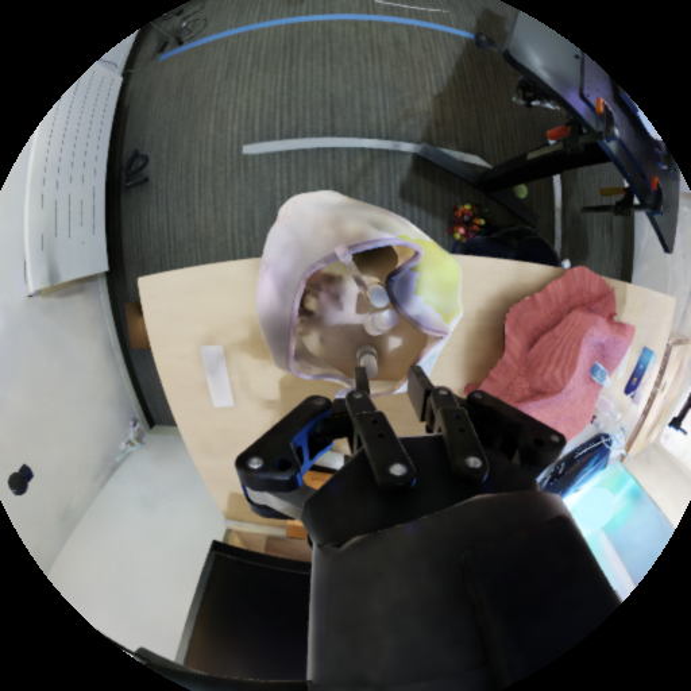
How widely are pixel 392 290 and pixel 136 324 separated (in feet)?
4.505

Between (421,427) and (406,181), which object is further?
(406,181)

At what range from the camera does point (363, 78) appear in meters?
0.684

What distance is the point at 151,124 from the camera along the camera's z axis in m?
0.688

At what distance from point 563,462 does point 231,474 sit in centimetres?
71.6

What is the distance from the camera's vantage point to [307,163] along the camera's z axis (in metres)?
0.841

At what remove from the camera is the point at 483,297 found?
296 mm

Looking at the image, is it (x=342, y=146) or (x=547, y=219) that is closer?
(x=342, y=146)

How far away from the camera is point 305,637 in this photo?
0.537 feet

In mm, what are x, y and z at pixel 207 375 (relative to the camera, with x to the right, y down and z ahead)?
(-194, 43, 329)

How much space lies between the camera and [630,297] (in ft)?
0.940

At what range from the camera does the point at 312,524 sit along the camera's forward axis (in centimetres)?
6.1

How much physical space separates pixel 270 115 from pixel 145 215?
0.732 metres

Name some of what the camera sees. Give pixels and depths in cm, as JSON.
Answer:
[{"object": "pearly white container", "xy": [311, 222], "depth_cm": 17.7}, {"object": "white rectangular strip", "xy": [216, 361], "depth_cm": 32.0}, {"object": "bottle", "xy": [366, 354], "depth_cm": 25.3}]

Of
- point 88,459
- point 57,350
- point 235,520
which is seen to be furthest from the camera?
point 88,459

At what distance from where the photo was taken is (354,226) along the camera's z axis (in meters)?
0.158

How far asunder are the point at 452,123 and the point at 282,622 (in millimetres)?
1500

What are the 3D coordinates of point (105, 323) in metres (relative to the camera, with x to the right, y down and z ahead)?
(-1.241, -0.115, 0.943)
